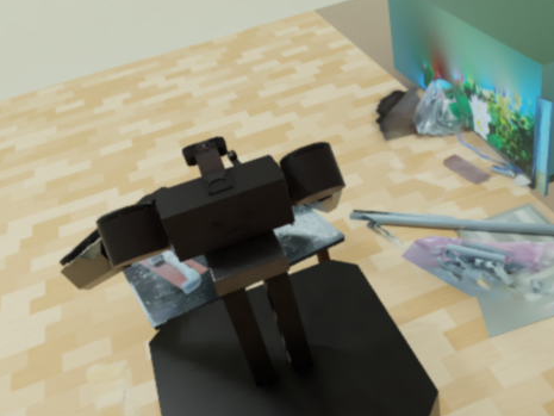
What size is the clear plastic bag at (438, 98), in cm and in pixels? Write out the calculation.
True size: about 24.3 cm
Opposite edges: (438, 77), (438, 135)
Apparent size = 135 - 77 = 58 px
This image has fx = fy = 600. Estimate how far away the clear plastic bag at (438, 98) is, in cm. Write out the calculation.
Depth = focal length * true size / apparent size = 600 * 24.3 / 58 = 251.4 cm
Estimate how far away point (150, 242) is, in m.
1.211
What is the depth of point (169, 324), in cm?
163.8
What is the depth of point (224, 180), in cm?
125.8
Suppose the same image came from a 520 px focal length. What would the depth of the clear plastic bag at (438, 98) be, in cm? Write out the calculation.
Depth = focal length * true size / apparent size = 520 * 24.3 / 58 = 217.9 cm
